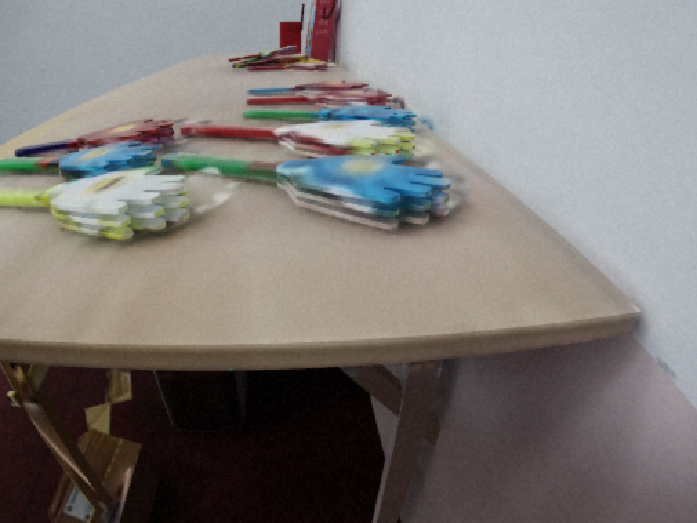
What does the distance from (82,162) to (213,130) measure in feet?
0.557

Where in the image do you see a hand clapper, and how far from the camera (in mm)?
[87,206], 239 mm

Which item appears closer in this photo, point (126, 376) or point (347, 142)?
point (347, 142)

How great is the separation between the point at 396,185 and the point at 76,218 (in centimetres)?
21.2

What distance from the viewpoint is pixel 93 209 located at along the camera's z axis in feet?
0.776

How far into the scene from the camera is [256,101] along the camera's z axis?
2.127 feet

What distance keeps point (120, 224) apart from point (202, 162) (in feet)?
0.420

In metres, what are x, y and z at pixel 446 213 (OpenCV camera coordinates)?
(0.067, -0.033, 0.290)

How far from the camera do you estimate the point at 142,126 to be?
430 mm

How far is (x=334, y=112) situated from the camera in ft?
1.661

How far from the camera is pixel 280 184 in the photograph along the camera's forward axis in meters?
0.322

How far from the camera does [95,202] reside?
9.61 inches

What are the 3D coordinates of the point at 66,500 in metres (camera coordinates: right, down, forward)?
(-0.538, 0.466, 0.627)

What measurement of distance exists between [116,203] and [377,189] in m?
0.164

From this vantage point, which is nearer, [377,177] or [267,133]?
[377,177]

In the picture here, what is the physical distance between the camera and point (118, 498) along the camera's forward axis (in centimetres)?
65.7

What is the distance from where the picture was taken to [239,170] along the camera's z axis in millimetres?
335
